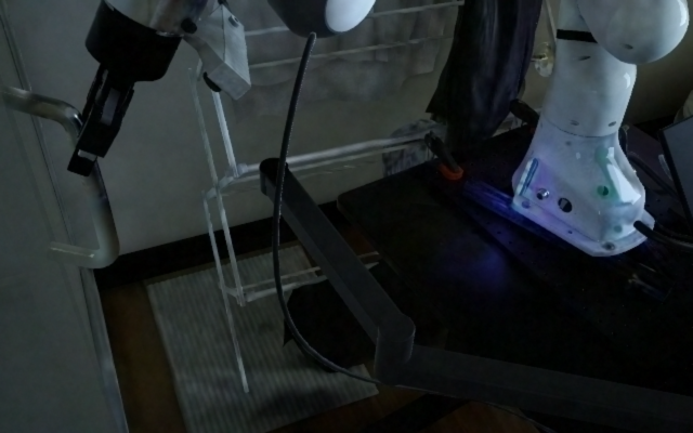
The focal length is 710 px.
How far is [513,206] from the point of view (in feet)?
3.566

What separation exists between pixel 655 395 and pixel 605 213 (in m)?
0.619

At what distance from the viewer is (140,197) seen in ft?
5.993

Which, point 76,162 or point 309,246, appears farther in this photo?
point 76,162

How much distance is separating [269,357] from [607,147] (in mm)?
1084

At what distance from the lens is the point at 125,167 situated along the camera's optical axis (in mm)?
1749

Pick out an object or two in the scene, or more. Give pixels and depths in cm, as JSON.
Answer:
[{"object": "drying rack", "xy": [243, 298], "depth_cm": 149.7}]

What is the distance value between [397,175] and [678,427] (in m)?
0.814

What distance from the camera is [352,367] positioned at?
1802mm

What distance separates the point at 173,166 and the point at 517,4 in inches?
37.98

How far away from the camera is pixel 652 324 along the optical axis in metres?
0.963

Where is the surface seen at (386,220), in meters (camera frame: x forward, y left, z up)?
(1.115, -0.062, -0.006)

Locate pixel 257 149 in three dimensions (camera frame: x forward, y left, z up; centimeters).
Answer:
(187.6, 23.6, 17.6)

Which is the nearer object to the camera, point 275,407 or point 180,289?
point 275,407

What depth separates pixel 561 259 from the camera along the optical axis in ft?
3.441

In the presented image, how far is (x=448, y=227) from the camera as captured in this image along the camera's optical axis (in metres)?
1.108

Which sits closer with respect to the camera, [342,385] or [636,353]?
[636,353]

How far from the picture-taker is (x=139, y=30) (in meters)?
0.601
